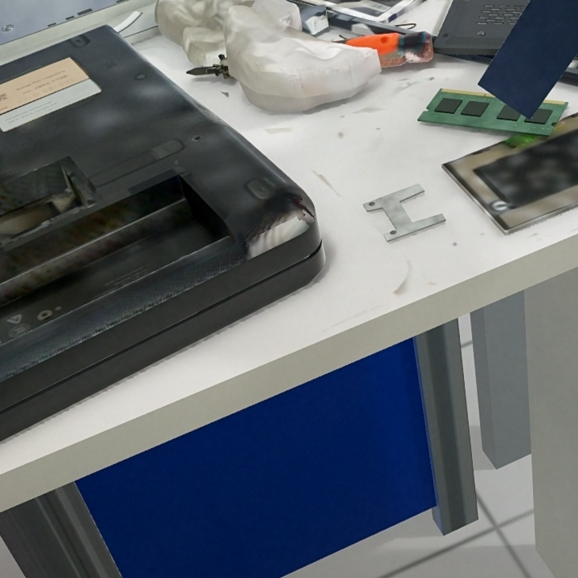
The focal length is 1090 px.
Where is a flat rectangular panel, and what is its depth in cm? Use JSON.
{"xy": [515, 175], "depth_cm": 47.4}
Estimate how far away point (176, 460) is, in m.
1.037
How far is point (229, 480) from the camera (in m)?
1.086
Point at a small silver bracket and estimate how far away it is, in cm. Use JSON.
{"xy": [397, 221], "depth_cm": 46.1}
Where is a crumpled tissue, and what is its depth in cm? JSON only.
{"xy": [291, 63], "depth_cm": 51.6}
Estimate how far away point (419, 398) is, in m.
1.135
